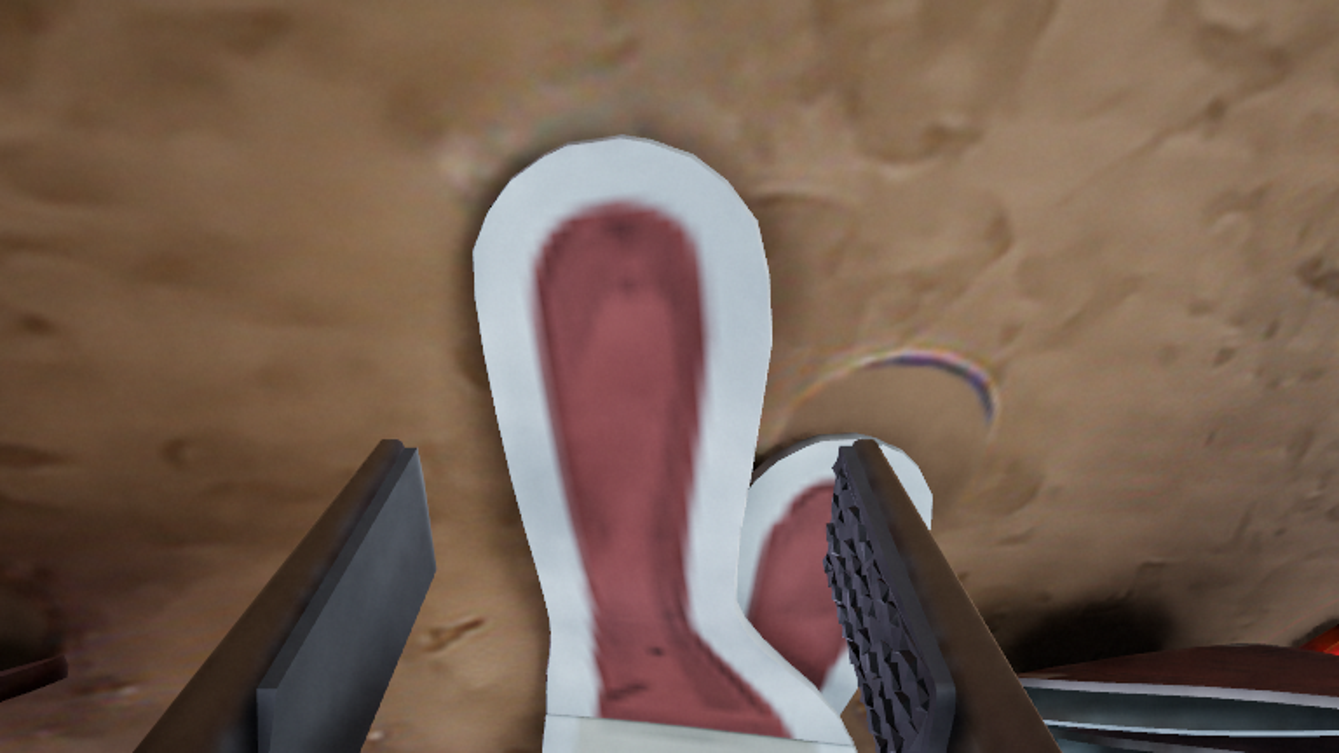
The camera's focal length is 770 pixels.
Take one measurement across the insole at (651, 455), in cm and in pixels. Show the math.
Actual size ~ 5.3 cm
Opposite edges: (510, 477), (756, 440)
Apparent size = sqrt((756 - 510)**2 + (477 - 440)**2) = 249 px
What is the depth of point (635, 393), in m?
0.150
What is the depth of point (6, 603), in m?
0.166
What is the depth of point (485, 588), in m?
0.193
